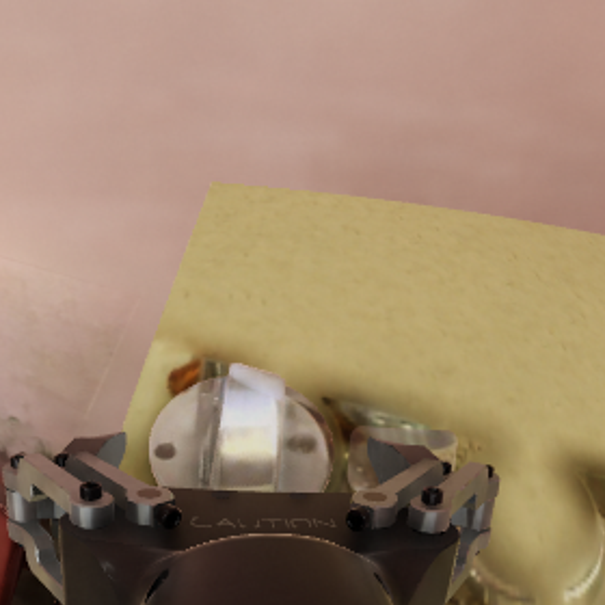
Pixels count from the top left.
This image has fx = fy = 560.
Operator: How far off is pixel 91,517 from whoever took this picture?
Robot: 106 millimetres
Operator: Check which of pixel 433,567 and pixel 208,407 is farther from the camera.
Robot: Pixel 208,407
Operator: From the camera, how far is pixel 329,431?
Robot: 252 millimetres
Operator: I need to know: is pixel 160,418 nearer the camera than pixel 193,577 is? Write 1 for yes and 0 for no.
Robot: 0
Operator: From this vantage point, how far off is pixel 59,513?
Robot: 143 millimetres
